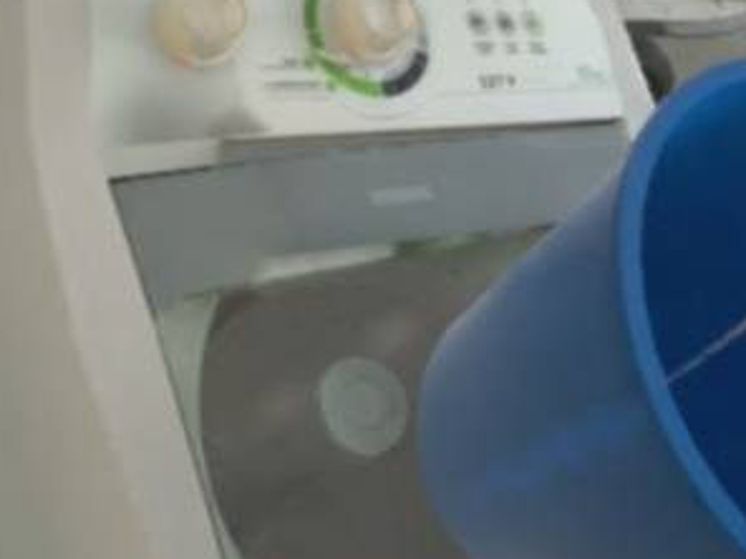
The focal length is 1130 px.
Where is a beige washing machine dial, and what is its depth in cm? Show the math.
Pixel: (371, 18)
Edge pixels: (335, 37), (415, 8)
Span in the image = √((415 − 335)² + (37 − 8)²) = 85 px
Physical span ≈ 5.9 cm
Depth = focal length × physical span / span in the image = 1130 × 5.9 / 85 = 78.4 cm
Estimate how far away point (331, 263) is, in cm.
73.2
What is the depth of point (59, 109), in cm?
67.1
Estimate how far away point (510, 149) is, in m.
0.86
